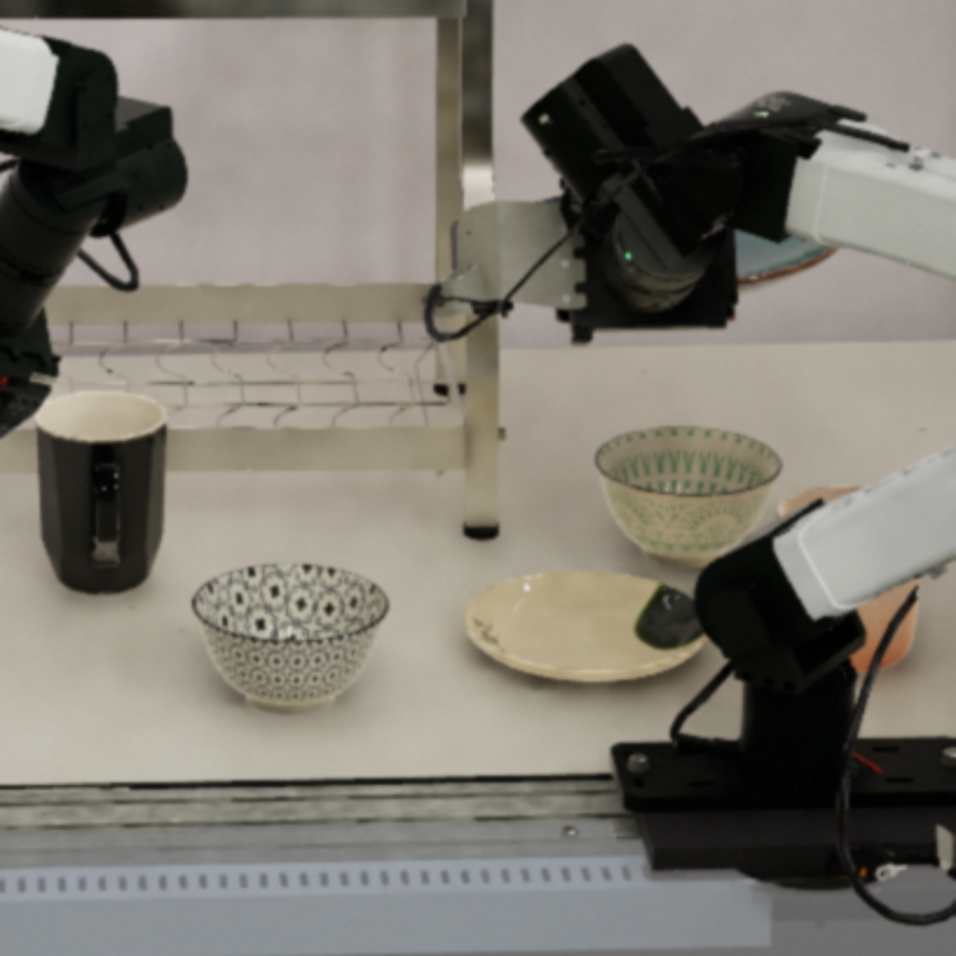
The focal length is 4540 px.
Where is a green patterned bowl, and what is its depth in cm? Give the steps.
Pixel: (661, 507)
Endpoints: (604, 496), (770, 496)
Apparent size = 770 - 604 = 166 px
True size ≈ 10.4 cm
Distance from the camera = focal length · true size / apparent size = 4540 · 10.4 / 166 = 284.4 cm
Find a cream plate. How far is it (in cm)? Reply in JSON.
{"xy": [561, 638], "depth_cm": 276.5}
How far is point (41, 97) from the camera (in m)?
2.571
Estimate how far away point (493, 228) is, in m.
2.546
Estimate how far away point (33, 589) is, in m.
2.857
